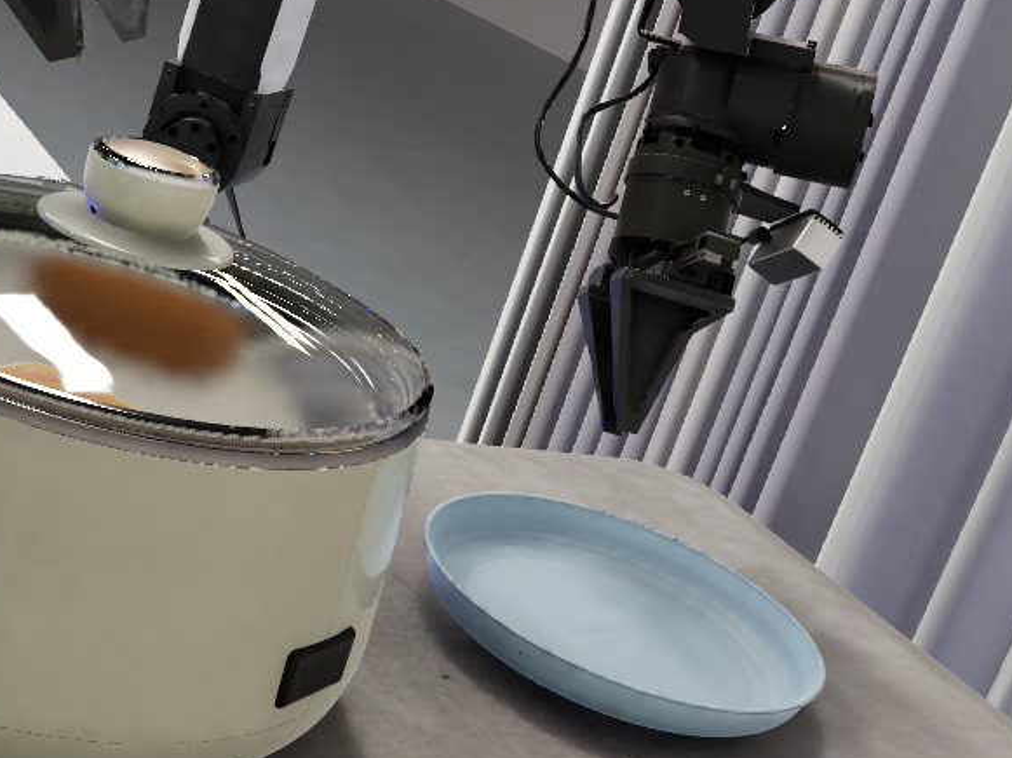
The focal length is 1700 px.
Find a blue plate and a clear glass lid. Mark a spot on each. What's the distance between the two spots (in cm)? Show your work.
Blue plate: pixel (603, 621), depth ≈ 81.6 cm
Clear glass lid: pixel (60, 279), depth ≈ 53.6 cm
Offset in the image plane ≈ 25.3 cm
Depth offset = 81.6 − 53.6 = 28.0 cm
Straight-line distance = √(offset in the image plane² + depth offset²) = √(25.3² + 28.0²) = 37.7 cm
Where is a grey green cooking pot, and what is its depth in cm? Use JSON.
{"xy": [2, 568], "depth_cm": 50.2}
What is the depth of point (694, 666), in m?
0.80
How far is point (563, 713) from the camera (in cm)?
72.3
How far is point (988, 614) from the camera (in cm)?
171.8
